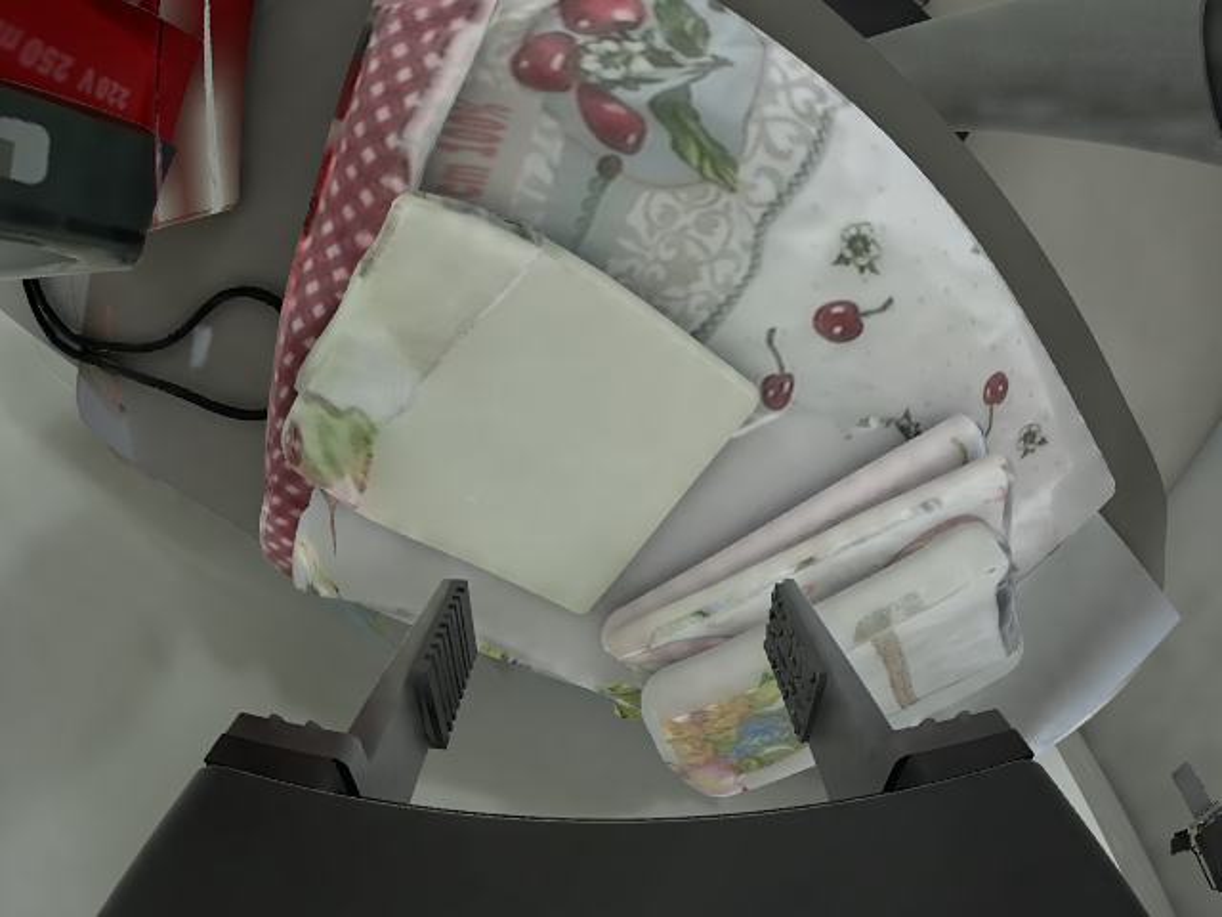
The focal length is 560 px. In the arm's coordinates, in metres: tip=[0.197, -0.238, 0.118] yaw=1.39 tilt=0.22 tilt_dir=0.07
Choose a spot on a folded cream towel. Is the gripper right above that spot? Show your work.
Folded cream towel: pixel (451, 356)
Spot straight below the gripper: (604, 461)
Gap right in the image ~ -0.055 m
Gap up in the image ~ 0.045 m
Image right, in the arm's axes = (cos(yaw), sin(yaw)) = (cos(1.39), sin(1.39)) = (0.180, 0.984)
Image up, in the arm's axes = (-sin(yaw), cos(yaw)) = (-0.984, 0.180)
Move = gap right * image right + gap up * image up = -0.055 * (0.180, 0.984) + 0.045 * (-0.984, 0.180) = (-0.054, -0.046) m
New position = tip + move = (0.197, -0.238) + (-0.054, -0.046) = (0.143, -0.284) m
Length of the move = sqrt((-0.054)**2 + (-0.046)**2) = 0.071 m
Lined up (within 0.02 m)? 0.071 >= 0.02, so no
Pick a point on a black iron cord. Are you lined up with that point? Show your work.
Black iron cord: pixel (243, 291)
Spot straight below the gripper: (604, 461)
Gap right in the image ~ -0.167 m
Gap up in the image ~ 0.069 m
Image right, in the arm's axes = (cos(yaw), sin(yaw)) = (cos(1.39), sin(1.39)) = (0.180, 0.984)
Image up, in the arm's axes = (-sin(yaw), cos(yaw)) = (-0.984, 0.180)
Move = gap right * image right + gap up * image up = -0.167 * (0.180, 0.984) + 0.069 * (-0.984, 0.180) = (-0.098, -0.152) m
New position = tip + move = (0.197, -0.238) + (-0.098, -0.152) = (0.099, -0.390) m
Length of the move = sqrt((-0.098)**2 + (-0.152)**2) = 0.181 m
Lined up (within 0.02 m)? 0.181 >= 0.02, so no
